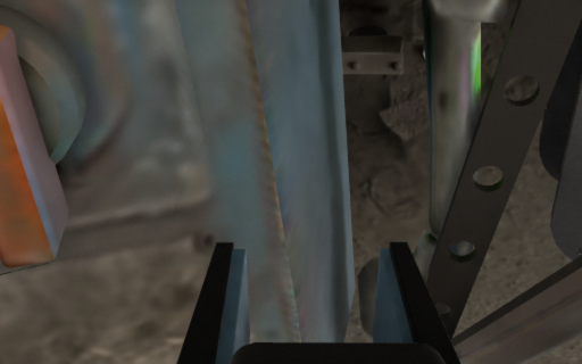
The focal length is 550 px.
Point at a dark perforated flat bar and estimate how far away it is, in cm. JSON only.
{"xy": [529, 33], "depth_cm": 17.5}
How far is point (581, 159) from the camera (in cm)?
57.5
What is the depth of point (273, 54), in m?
0.153
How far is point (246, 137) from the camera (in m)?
0.153
